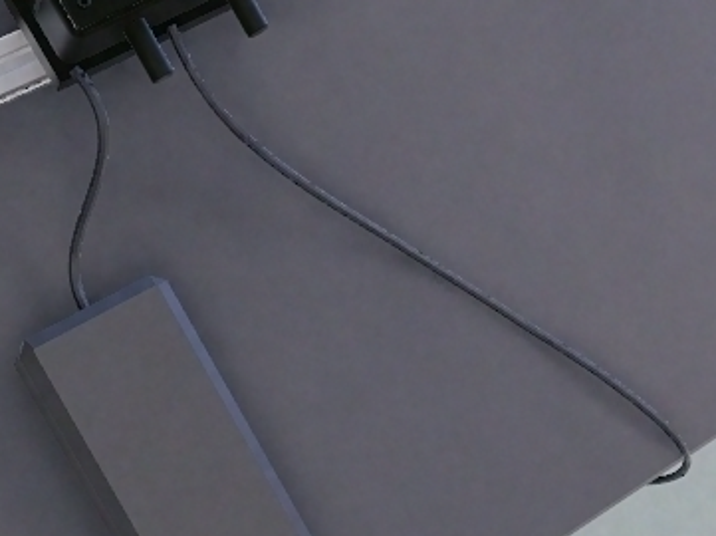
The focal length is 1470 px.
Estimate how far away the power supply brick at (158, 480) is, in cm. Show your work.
True size: about 6.5 cm
Opposite edges: (99, 515), (250, 428)
Size in pixels = sqrt((250 - 99)^2 + (515 - 428)^2) = 174 px
Depth = focal length * true size / size in pixels = 1470 * 6.5 / 174 = 54.9 cm
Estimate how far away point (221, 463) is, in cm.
55.0
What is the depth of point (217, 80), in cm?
60.4
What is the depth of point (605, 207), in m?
0.656
